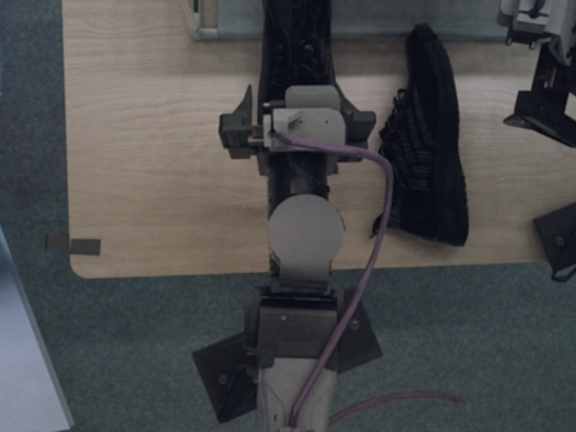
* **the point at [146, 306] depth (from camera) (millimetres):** 1328
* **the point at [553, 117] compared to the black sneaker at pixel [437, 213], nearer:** point at [553, 117]
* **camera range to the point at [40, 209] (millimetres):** 1325
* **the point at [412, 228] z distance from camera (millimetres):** 653
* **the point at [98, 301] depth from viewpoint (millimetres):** 1328
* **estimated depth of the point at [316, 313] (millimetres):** 462
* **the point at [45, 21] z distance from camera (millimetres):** 1320
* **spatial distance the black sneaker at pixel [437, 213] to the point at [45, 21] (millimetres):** 1128
